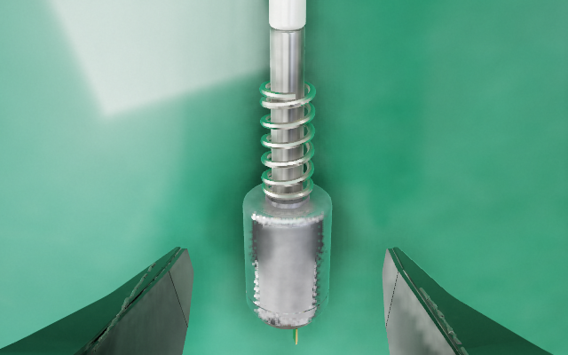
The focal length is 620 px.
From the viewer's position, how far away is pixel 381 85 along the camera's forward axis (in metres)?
0.143

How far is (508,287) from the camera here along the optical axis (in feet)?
0.550

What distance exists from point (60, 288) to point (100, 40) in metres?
0.074

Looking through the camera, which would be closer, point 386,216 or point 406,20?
point 406,20

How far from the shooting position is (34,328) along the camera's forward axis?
7.18 inches

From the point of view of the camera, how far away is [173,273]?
0.132 metres

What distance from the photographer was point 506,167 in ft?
0.495

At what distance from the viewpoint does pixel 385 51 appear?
0.456 feet

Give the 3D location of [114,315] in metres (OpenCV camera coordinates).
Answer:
(-0.028, 0.022, 0.100)

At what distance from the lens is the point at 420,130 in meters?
0.147

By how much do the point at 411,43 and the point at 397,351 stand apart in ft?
0.219

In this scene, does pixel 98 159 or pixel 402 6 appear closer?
pixel 402 6

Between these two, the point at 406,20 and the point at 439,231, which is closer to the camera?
the point at 406,20

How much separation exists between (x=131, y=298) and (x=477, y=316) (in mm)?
58

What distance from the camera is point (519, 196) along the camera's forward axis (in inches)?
6.08

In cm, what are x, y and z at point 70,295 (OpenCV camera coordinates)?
(-6.1, 3.4, 17.6)

